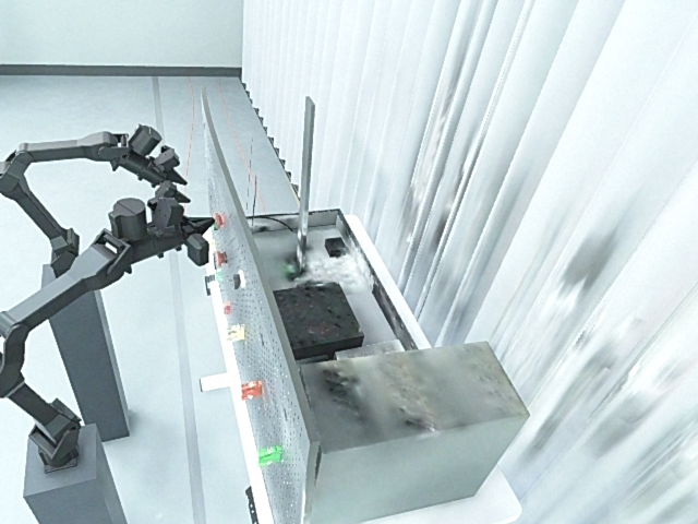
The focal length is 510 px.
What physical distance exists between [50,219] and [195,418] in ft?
3.650

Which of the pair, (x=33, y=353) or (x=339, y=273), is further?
(x=33, y=353)

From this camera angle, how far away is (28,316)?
2.818 feet

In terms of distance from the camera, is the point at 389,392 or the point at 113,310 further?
the point at 113,310

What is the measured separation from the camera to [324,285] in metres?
1.552

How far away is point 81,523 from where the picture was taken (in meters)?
1.220

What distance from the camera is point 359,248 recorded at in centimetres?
175.3

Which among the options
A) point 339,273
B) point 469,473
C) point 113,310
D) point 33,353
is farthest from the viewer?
point 113,310

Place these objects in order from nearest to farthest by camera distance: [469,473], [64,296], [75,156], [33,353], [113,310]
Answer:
[64,296]
[469,473]
[75,156]
[33,353]
[113,310]

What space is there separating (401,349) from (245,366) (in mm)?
481

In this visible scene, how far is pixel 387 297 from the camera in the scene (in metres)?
1.583

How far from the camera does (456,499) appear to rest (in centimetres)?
119.2

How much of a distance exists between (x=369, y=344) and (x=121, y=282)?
1725 mm

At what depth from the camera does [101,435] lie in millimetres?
1996

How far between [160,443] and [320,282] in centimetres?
102.0

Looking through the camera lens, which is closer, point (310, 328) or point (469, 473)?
point (469, 473)

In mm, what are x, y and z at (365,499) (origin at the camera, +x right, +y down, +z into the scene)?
(35, 487, 1044)

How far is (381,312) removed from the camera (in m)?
1.618

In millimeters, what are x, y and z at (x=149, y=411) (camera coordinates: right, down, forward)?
(-846, 633, 2162)

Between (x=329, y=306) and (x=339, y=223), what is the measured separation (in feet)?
1.573

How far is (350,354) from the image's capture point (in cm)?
141.1

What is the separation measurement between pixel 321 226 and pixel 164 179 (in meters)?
0.646

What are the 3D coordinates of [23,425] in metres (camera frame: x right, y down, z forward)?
(-1.301, 0.652, 2.034)
